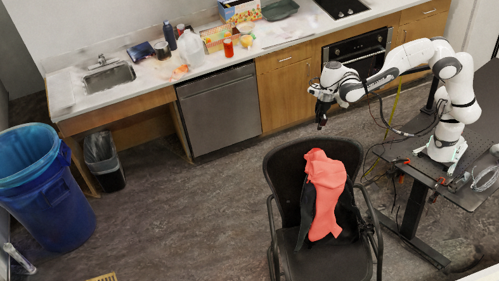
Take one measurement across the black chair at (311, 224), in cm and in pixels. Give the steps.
True span: about 56.4 cm
Edges: (270, 230), (377, 216)
Apparent span = sqrt((377 - 270)^2 + (230 - 216)^2) = 108 px
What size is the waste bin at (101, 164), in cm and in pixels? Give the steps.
True span: about 50.0 cm
Edges: (93, 133), (111, 192)
Apparent span = sqrt((111 - 93)^2 + (192 - 133)^2) = 62 px
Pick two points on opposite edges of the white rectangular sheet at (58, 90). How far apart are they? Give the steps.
True span: about 18.0 cm
Edges: (48, 93), (72, 88)
Apparent span = sqrt((72 - 48)^2 + (93 - 88)^2) = 25 px
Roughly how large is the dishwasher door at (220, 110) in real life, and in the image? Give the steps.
True span: about 59.8 cm
Edges: (184, 122), (257, 98)
Apparent span = sqrt((257 - 184)^2 + (122 - 98)^2) = 77 px
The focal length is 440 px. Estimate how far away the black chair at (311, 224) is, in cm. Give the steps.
Depth = focal length * true span / apparent span = 440 * 56.4 / 108 = 229.8 cm
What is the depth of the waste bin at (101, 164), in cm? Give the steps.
Depth = focal length * true span / apparent span = 440 * 50.0 / 62 = 354.8 cm
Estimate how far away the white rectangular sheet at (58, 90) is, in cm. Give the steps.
Depth = focal length * true span / apparent span = 440 * 18.0 / 25 = 316.8 cm
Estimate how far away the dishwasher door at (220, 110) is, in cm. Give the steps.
Depth = focal length * true span / apparent span = 440 * 59.8 / 77 = 341.7 cm
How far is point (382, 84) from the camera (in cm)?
189.4
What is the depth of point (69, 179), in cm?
295.0
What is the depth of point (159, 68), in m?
3.152
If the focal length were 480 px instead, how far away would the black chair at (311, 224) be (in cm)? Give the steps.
Depth = focal length * true span / apparent span = 480 * 56.4 / 108 = 250.7 cm
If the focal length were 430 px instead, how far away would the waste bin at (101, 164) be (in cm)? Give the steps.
Depth = focal length * true span / apparent span = 430 * 50.0 / 62 = 346.8 cm
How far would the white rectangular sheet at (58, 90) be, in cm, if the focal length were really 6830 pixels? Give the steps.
Depth = focal length * true span / apparent span = 6830 * 18.0 / 25 = 4917.6 cm
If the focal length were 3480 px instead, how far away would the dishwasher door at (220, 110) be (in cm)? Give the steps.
Depth = focal length * true span / apparent span = 3480 * 59.8 / 77 = 2702.6 cm
